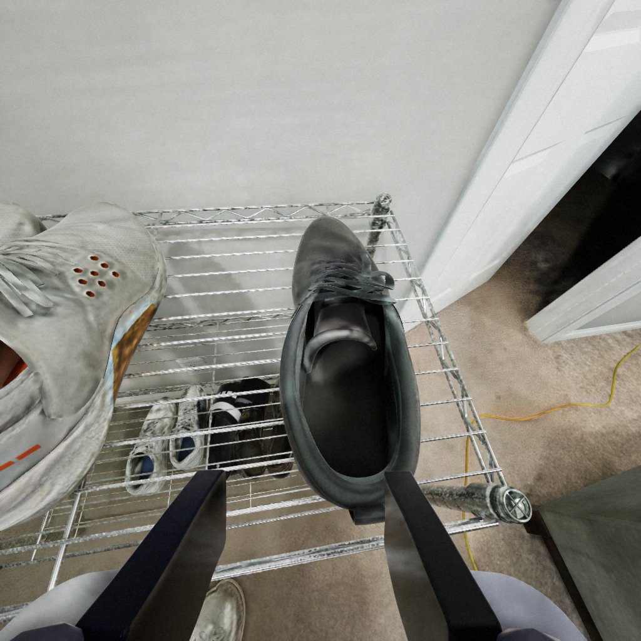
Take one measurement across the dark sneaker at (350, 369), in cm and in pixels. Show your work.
Physical size ≈ 9.2 cm
Edge pixels: (279, 381), (411, 359)
Apparent size = √((411 − 279)² + (381 − 359)²) = 134 px
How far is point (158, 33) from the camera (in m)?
0.262
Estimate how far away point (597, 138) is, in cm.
79.7
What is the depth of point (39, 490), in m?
0.163
